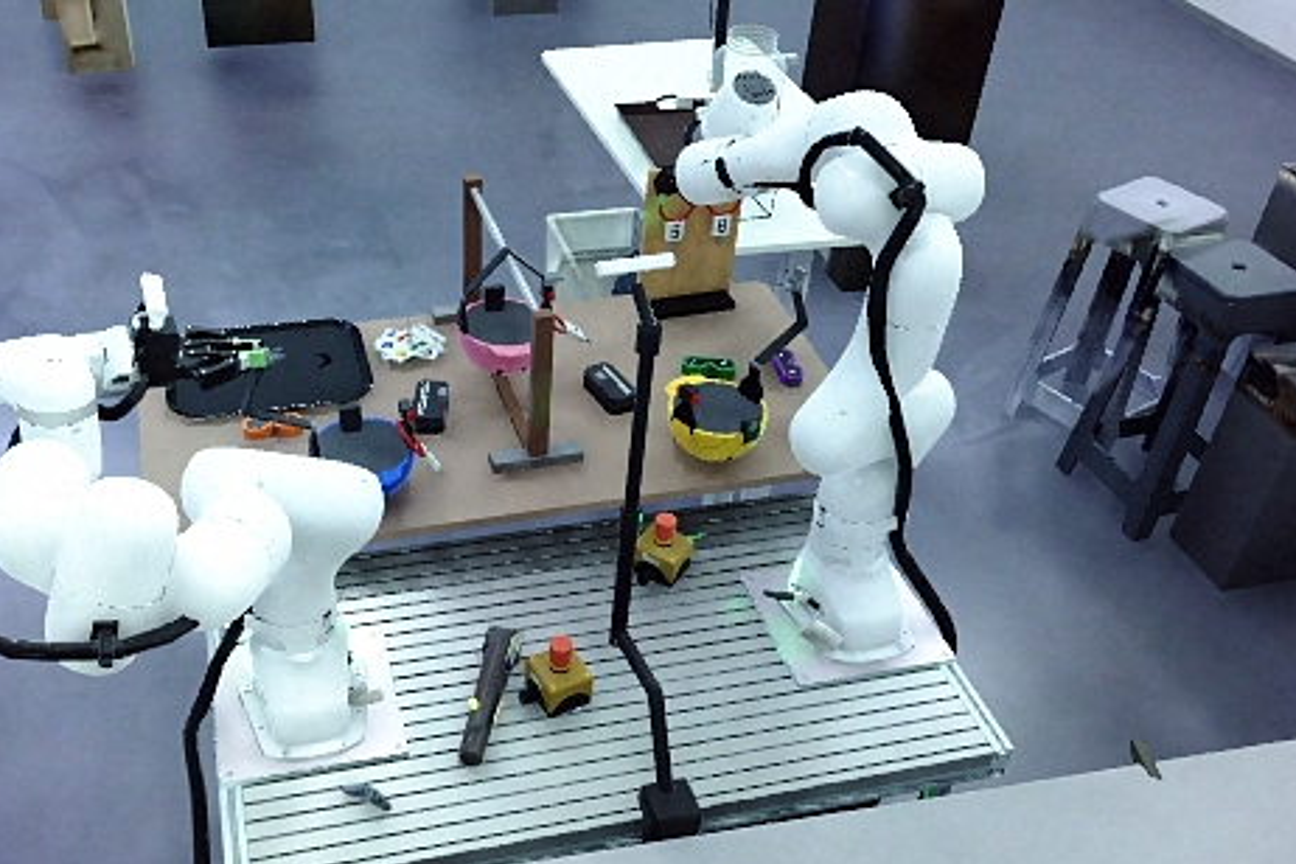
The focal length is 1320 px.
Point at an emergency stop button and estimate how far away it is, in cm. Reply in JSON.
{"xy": [568, 688], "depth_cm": 183.6}
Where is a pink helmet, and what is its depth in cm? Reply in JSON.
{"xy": [481, 326], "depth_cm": 224.7}
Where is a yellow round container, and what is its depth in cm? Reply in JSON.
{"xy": [713, 419], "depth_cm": 218.9}
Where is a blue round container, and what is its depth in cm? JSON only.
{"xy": [360, 436], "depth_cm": 207.0}
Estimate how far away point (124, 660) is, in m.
1.402
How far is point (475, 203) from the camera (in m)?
2.298
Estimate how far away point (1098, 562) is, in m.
3.319
